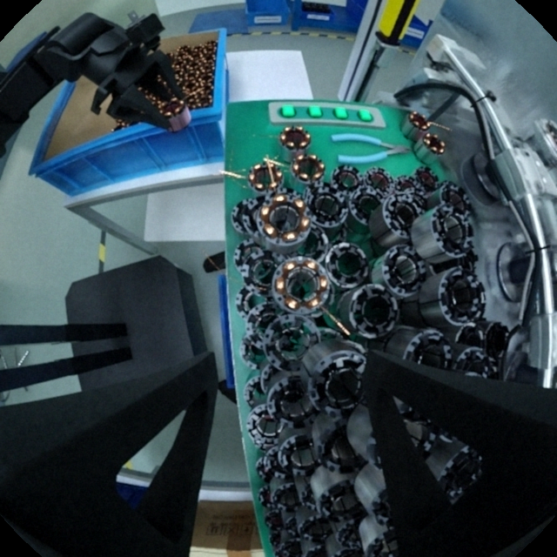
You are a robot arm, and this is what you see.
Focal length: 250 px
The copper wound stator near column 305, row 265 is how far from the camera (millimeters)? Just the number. 159
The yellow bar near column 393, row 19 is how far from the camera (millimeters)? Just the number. 161
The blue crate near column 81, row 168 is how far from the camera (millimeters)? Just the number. 404
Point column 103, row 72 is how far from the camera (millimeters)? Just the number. 160
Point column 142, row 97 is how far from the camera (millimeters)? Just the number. 197
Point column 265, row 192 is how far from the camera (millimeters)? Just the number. 240
